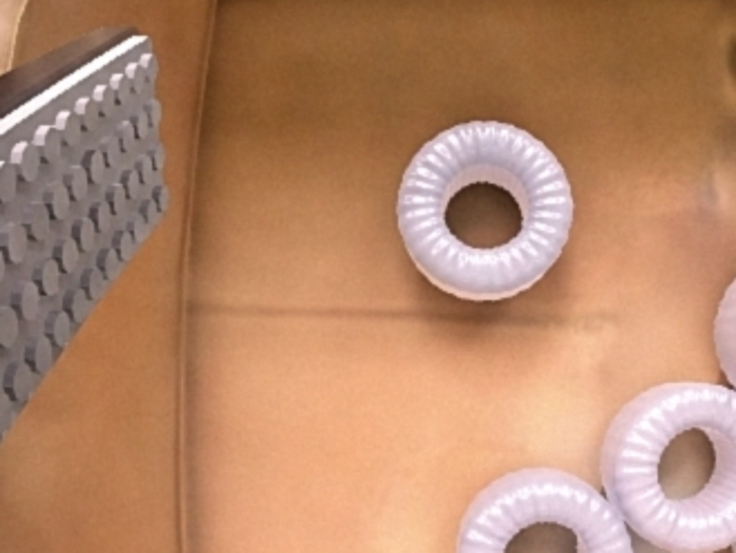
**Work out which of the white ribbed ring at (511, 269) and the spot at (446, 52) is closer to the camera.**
The white ribbed ring at (511, 269).

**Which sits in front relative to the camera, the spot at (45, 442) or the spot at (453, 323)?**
The spot at (45, 442).

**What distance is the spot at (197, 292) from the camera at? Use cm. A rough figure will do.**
35 centimetres.

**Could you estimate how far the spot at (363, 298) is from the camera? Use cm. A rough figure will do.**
34 centimetres.

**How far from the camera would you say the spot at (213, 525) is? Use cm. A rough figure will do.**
34 centimetres.

